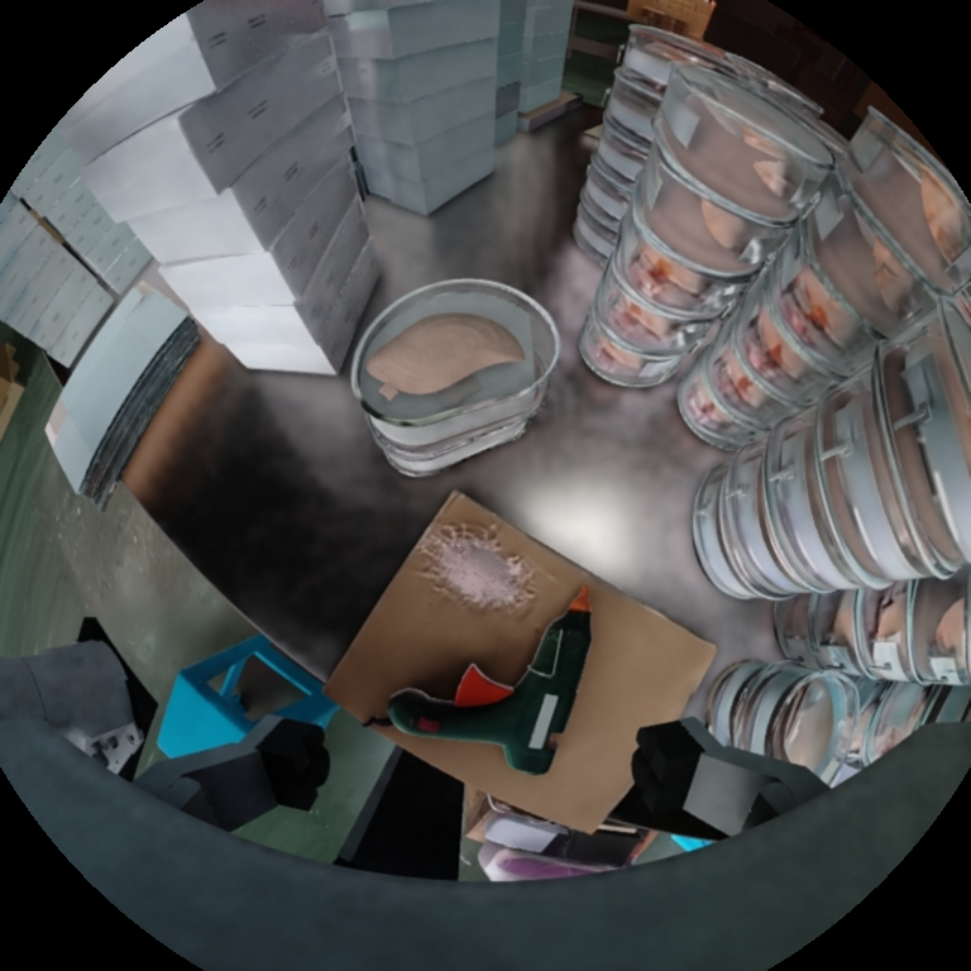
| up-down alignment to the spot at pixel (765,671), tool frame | down 4.4 in |
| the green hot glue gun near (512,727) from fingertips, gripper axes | right 1.0 in; down 5.6 in; forward 8.4 in |
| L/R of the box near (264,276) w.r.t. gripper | left |
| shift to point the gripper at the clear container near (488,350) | right 0.1 in; up 6.7 in |
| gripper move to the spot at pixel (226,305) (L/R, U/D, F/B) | left 9.4 in; up 9.3 in; forward 7.7 in |
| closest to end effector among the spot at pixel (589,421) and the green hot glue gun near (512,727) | the green hot glue gun near (512,727) |
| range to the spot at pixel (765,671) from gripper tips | 13.9 in |
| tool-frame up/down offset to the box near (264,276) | up 9.3 in |
